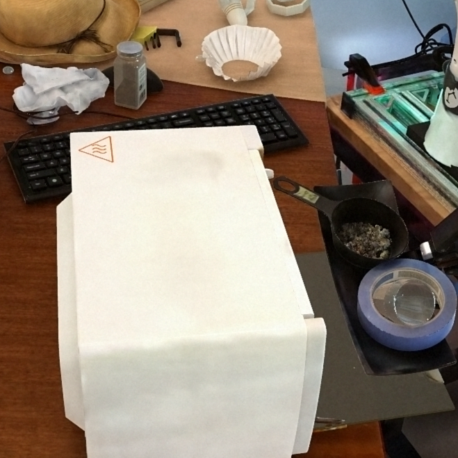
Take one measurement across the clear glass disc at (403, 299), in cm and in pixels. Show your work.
Physical span ≈ 4.8 cm
Edges: (403, 279), (403, 325)
Span in pixels = 325 − 279 = 46 px
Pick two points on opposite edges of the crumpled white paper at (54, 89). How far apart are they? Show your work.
Physical span ≈ 13.8 cm
Edges: (18, 87), (104, 93)
Span in pixels = √((104 − 18)² + (93 − 87)²) = 86 px
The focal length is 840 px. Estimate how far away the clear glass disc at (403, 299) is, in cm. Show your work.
Depth = focal length × physical span / span in pixels = 840 × 4.8 / 46 = 87.7 cm
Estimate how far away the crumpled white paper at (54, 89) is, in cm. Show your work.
Depth = focal length × physical span / span in pixels = 840 × 13.8 / 86 = 134.8 cm
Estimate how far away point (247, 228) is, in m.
0.872
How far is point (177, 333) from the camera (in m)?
0.746
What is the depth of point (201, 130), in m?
1.016
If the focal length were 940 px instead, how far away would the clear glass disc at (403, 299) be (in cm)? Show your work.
Depth = focal length × physical span / span in pixels = 940 × 4.8 / 46 = 98.1 cm
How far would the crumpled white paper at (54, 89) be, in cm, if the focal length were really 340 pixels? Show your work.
Depth = focal length × physical span / span in pixels = 340 × 13.8 / 86 = 54.6 cm
